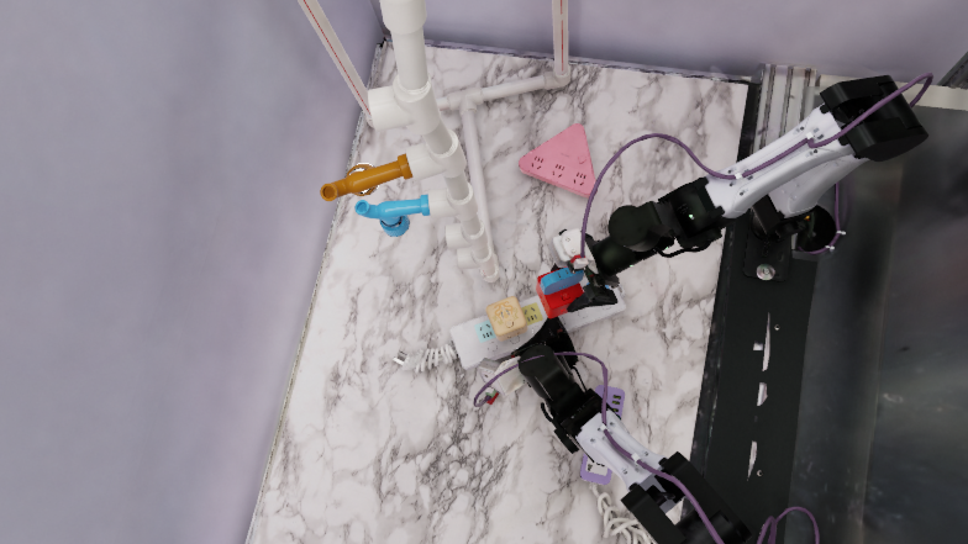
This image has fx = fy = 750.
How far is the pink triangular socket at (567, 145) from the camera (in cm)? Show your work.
Actual size: about 12.0 cm
Endpoints: (552, 184), (576, 123)
Size in the image = sqrt((576 - 552)^2 + (184 - 123)^2) = 66 px
Depth = focal length * actual size / size in the image = 750 * 12.0 / 66 = 136.4 cm
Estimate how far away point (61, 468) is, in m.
0.838
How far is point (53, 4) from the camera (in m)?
0.699
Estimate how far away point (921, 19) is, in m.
1.193
